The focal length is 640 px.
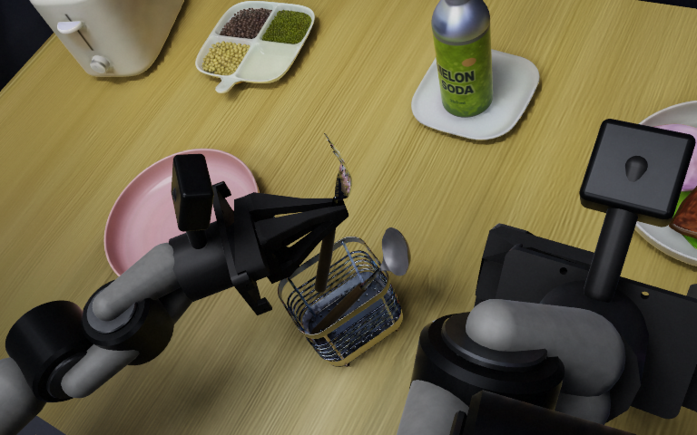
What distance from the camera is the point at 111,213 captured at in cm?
80.9

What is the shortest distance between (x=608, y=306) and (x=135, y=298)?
347mm

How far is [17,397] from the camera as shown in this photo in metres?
0.488

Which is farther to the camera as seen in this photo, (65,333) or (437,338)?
(65,333)

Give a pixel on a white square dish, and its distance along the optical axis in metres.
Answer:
(515,82), 0.800 metres

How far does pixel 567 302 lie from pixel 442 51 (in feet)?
1.523

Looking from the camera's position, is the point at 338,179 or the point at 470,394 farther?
the point at 338,179

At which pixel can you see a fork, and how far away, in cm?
[322,260], 58.5 cm

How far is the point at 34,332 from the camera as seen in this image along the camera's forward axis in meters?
0.497

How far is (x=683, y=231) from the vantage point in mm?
642

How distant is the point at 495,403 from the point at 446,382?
34 millimetres

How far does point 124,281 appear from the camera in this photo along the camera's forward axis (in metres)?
0.496

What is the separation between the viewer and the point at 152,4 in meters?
0.962

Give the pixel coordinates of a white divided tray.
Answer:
[258, 61]

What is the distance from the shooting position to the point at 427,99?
818 mm

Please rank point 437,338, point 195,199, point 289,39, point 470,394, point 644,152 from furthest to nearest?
point 289,39
point 195,199
point 644,152
point 437,338
point 470,394

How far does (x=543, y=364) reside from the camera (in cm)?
24.7

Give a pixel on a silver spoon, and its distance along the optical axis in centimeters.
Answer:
(397,256), 59.1 centimeters

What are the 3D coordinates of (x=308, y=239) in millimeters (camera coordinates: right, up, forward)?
(-34, -19, 544)

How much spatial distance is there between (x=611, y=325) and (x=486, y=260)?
0.106 metres

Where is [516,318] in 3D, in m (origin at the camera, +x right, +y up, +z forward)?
(0.065, -0.039, 0.246)
